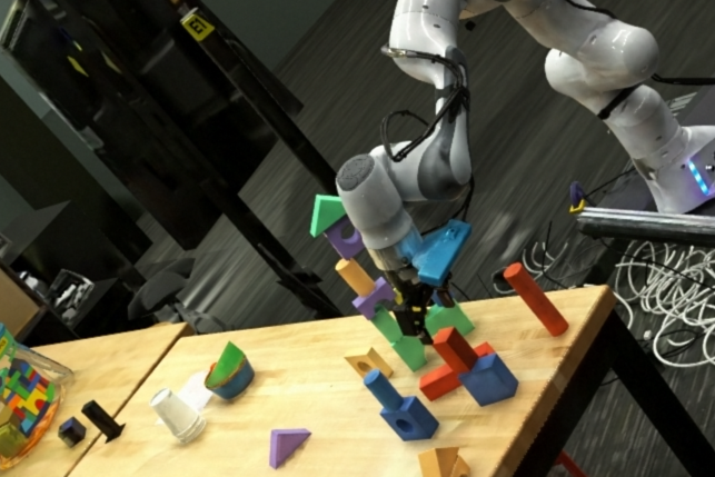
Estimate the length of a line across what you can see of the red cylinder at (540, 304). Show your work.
True size: about 15.8 cm
Edge pixels: (509, 266), (563, 333)
Size in the image = sqrt((563 - 509)^2 + (333 - 266)^2) = 86 px
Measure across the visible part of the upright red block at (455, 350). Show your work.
True size: about 8.7 cm
Edge pixels: (439, 331), (471, 369)
Size in the image = sqrt((471 - 439)^2 + (369 - 331)^2) = 50 px
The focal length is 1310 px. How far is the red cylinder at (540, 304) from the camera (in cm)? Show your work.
Depth = focal length * true size / size in the image = 1310 * 15.8 / 86 = 240.7 cm
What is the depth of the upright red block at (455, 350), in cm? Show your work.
Depth = focal length * true size / size in the image = 1310 * 8.7 / 50 = 227.9 cm
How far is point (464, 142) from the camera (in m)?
2.08
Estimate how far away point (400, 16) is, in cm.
216.0
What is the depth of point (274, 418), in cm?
279.5
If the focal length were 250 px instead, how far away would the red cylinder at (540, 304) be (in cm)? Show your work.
Depth = focal length * true size / size in the image = 250 * 15.8 / 86 = 45.9 cm
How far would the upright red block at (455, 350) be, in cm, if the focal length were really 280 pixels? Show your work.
Depth = focal length * true size / size in the image = 280 * 8.7 / 50 = 48.7 cm
